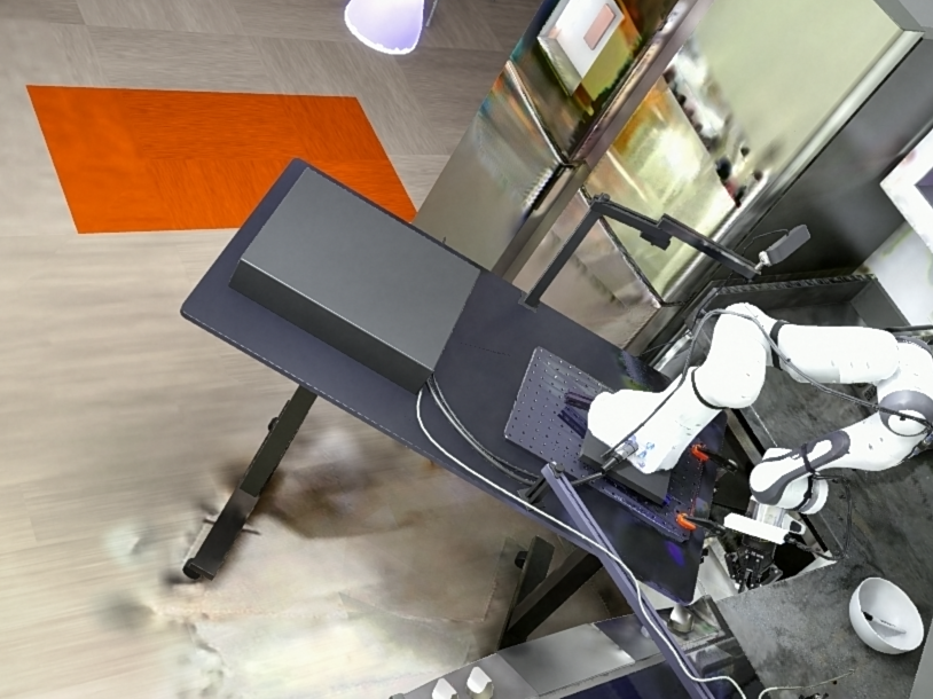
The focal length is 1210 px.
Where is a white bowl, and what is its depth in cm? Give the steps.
Pixel: (904, 614)
Edges: (856, 589), (915, 648)
Apparent size = √((915 − 856)² + (648 − 589)²) = 83 px
Actual size ≈ 17.3 cm
Distance = focal length × actual size / apparent size = 1210 × 17.3 / 83 = 252.2 cm
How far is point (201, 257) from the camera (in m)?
3.68
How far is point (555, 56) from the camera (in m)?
3.29
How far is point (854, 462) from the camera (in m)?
2.47
